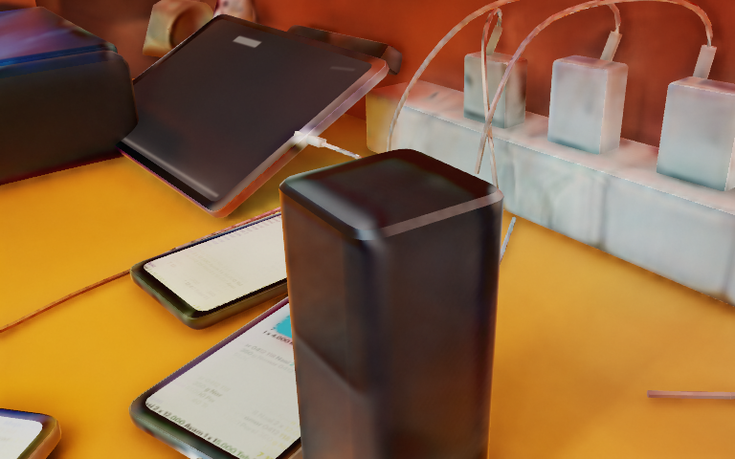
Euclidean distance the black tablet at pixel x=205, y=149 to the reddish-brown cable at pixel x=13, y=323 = 0.215 m
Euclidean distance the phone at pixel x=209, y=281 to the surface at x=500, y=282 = 0.168 m
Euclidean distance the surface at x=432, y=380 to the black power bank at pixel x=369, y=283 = 0.046 m
